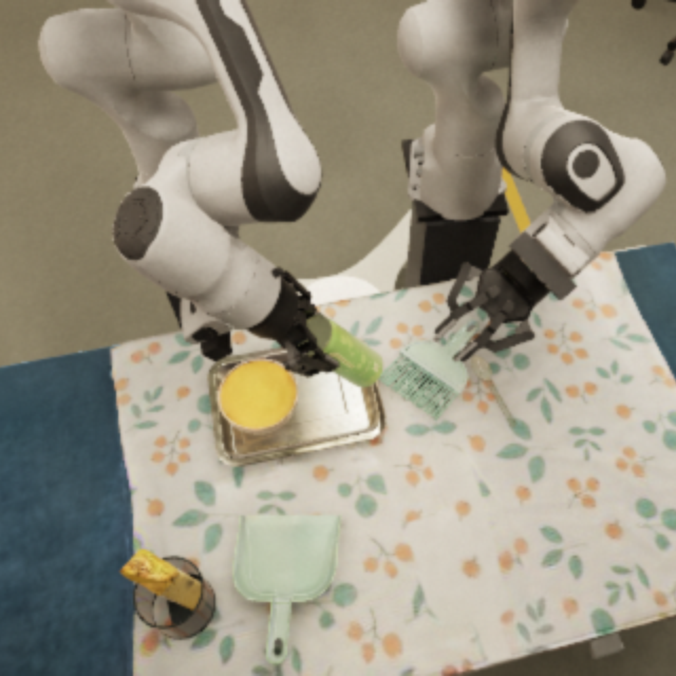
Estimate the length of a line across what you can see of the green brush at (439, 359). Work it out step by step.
Physical size ≈ 10.7 cm
Opposite edges: (416, 340), (466, 381)
Size in pixels = sqrt((466 - 416)^2 + (381 - 340)^2) = 65 px
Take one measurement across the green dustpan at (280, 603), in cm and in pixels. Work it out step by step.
Physical size ≈ 19.4 cm
Opposite edges: (275, 665), (289, 515)
Size in pixels = sqrt((289 - 275)^2 + (665 - 515)^2) = 151 px
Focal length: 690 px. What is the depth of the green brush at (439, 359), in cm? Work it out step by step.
Distance = focal length * physical size / size in pixels = 690 * 10.7 / 65 = 113.6 cm
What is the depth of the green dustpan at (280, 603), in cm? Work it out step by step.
Distance = focal length * physical size / size in pixels = 690 * 19.4 / 151 = 88.6 cm
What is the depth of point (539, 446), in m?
1.038
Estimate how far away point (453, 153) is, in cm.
115.5
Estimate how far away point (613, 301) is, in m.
1.185
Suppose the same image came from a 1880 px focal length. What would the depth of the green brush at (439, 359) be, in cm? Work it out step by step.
Distance = focal length * physical size / size in pixels = 1880 * 10.7 / 65 = 309.5 cm
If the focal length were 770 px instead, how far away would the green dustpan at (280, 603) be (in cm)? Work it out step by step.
Distance = focal length * physical size / size in pixels = 770 * 19.4 / 151 = 98.9 cm
